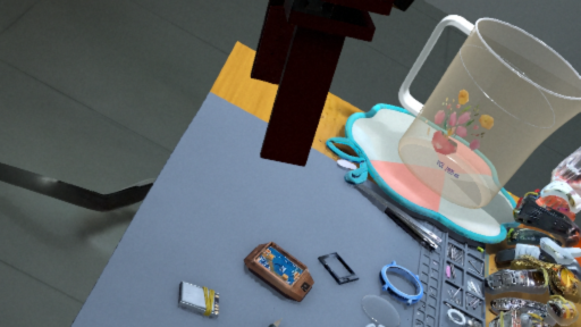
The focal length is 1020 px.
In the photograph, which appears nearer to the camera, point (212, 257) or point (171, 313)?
point (171, 313)

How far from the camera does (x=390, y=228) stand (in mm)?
963

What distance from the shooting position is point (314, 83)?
46.7 centimetres

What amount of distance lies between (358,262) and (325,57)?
0.452 metres

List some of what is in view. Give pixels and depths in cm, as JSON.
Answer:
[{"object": "silver battery", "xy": [194, 294], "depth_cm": 74.4}, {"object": "clear plastic pitcher", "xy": [491, 72], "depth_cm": 96.8}, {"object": "teal edged flower coaster", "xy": [370, 147], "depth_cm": 105.1}, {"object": "copper watch case", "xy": [295, 286], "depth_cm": 80.4}]

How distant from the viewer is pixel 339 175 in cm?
99.6

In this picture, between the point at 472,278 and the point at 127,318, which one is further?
the point at 472,278

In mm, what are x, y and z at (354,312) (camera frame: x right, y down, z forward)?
(52, 121, 830)

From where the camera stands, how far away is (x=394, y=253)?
93.1 cm

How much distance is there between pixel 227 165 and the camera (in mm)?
912

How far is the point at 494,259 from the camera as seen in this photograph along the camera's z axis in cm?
101.5

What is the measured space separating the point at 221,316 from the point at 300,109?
1.022ft

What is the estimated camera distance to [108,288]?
712mm

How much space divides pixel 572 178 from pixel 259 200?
352mm

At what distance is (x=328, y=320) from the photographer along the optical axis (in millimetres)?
805

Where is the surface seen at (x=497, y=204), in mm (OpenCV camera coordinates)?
(221, 44, 1089)

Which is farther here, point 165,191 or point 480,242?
point 480,242

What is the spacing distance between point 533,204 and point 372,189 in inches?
6.46
